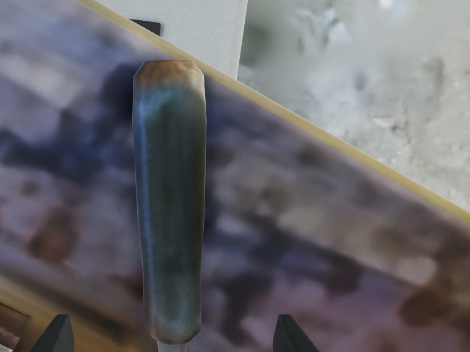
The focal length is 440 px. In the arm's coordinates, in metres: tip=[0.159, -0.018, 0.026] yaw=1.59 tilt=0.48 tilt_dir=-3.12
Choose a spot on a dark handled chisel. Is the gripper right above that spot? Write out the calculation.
Dark handled chisel: at (171, 242)
Going straight down, the gripper lands at: (173, 268)
Gap right in the picture ~ -0.001 m
Gap up in the picture ~ 0.010 m
Picture right, in the arm's axes = (cos(yaw), sin(yaw)) = (cos(1.59), sin(1.59)) = (-0.019, 1.000)
Picture up, in the arm's axes = (-sin(yaw), cos(yaw)) = (-1.000, -0.019)
Move = gap right * picture right + gap up * picture up = -0.001 * (-0.019, 1.000) + 0.010 * (-1.000, -0.019) = (-0.010, -0.001) m
Target = tip + move = (0.159, -0.018) + (-0.010, -0.001) = (0.149, -0.019) m
Distance to move = sqrt((-0.010)**2 + (-0.001)**2) = 0.010 m
Lined up (within 0.02 m)? 0.010 < 0.02, so yes
